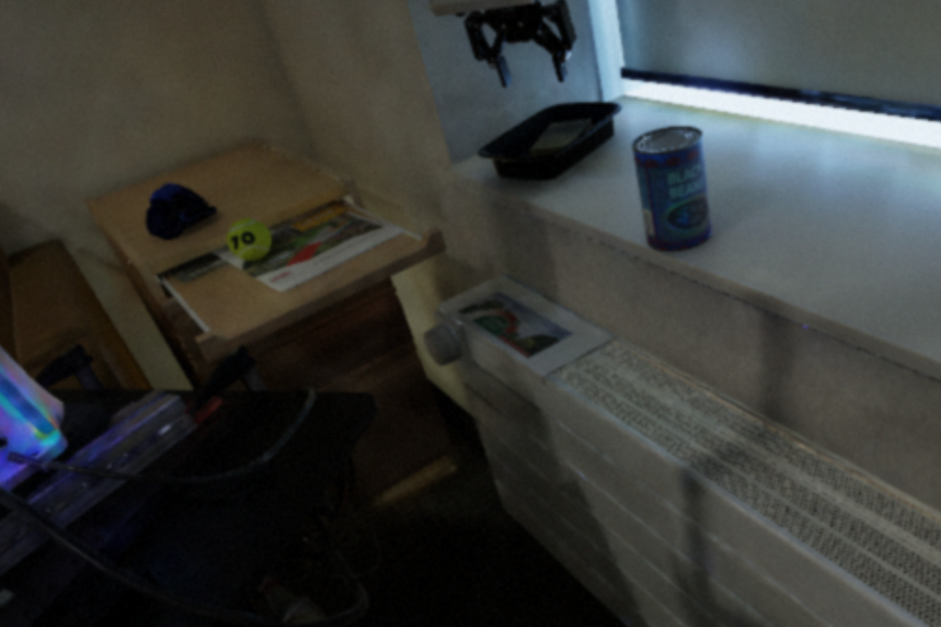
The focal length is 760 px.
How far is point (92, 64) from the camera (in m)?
1.55
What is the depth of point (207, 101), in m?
1.69
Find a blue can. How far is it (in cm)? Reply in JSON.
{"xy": [659, 185], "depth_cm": 79.3}
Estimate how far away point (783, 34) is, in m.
1.03
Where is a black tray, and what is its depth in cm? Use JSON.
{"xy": [501, 151], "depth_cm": 114.6}
